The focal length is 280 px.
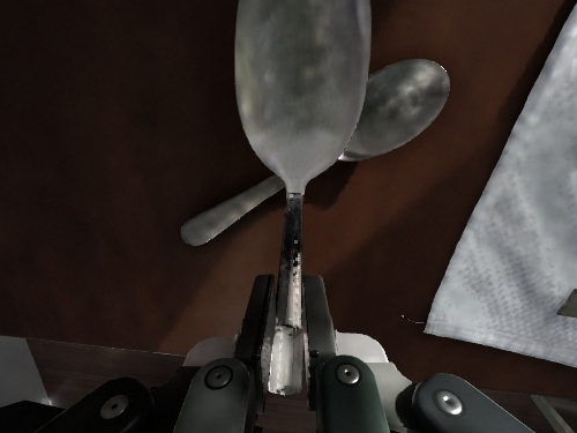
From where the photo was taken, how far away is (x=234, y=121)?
0.410 feet

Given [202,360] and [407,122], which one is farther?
[407,122]

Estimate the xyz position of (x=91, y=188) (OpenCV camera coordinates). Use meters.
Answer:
(-0.096, -0.013, 0.139)

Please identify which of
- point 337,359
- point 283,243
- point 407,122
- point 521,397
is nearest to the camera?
point 337,359

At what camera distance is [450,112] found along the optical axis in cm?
11.9

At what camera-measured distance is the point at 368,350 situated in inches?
2.61

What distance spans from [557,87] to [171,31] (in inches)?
6.09

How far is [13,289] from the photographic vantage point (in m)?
0.165

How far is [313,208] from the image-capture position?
138 mm

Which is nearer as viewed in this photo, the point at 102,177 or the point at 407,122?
the point at 407,122

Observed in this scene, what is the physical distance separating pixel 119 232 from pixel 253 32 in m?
0.125

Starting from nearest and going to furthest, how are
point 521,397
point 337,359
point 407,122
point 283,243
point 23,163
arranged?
point 337,359 < point 283,243 < point 407,122 < point 23,163 < point 521,397

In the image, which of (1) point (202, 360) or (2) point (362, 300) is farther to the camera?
(2) point (362, 300)

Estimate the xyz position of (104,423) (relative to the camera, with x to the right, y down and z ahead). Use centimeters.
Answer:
(-3.3, 3.7, 4.8)

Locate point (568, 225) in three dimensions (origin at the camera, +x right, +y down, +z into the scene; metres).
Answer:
(0.139, 0.005, 0.132)

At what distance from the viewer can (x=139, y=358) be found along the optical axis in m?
1.266

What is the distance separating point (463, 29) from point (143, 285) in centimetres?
19.6

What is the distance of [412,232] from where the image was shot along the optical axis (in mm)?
141

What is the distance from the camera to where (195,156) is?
131 mm

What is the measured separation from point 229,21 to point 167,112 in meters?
0.044

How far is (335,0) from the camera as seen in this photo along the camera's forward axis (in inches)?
2.56

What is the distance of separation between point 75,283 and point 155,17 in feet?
0.475

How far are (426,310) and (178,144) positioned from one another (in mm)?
163
